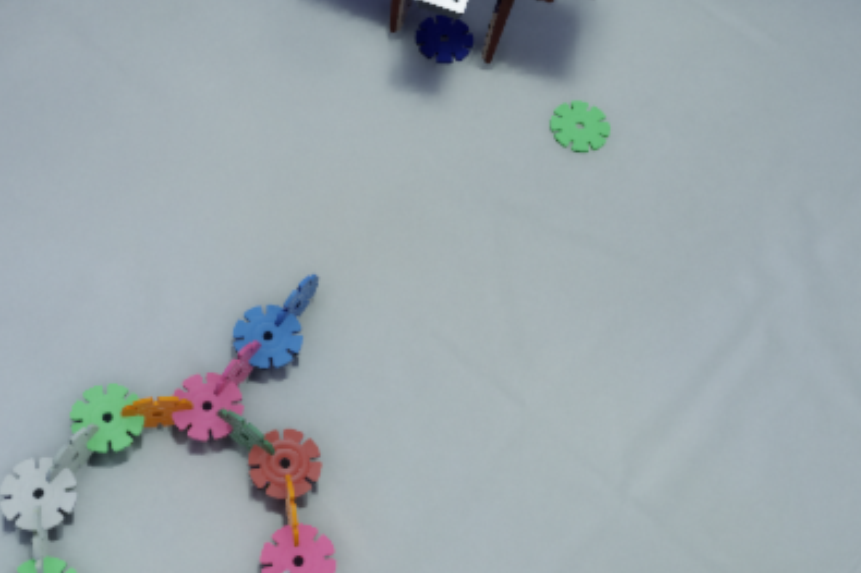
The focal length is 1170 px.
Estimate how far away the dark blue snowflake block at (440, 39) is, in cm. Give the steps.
Real span ≈ 3.3 cm
Edge pixels: (414, 39), (473, 39)
Span in pixels = 473 - 414 = 59 px
Distance = focal length * real span / span in pixels = 1170 * 3.3 / 59 = 65.4 cm
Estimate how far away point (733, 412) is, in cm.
57.3
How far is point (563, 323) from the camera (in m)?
0.587
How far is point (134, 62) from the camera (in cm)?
63.5
